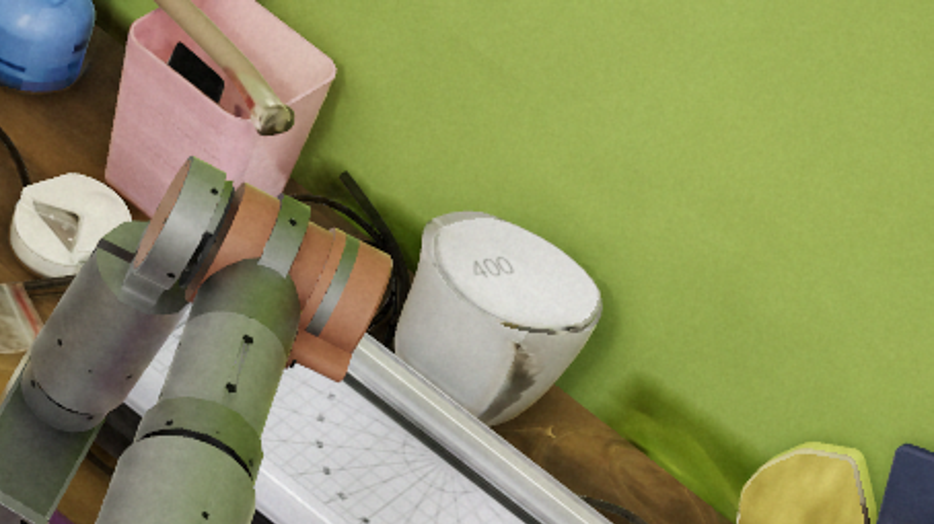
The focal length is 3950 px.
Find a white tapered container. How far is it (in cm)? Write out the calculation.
Pixel: (484, 352)
Edge pixels: (419, 257), (564, 369)
Span in the image = sqrt((564 - 419)^2 + (369 - 257)^2) = 183 px
Actual span: about 9.6 cm
Depth = focal length * actual span / span in the image = 3950 * 9.6 / 183 = 207.2 cm
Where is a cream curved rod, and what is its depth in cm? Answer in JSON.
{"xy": [268, 109], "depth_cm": 203.5}
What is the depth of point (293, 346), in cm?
165.0
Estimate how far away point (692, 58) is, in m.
1.95
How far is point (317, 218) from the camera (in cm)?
216.2
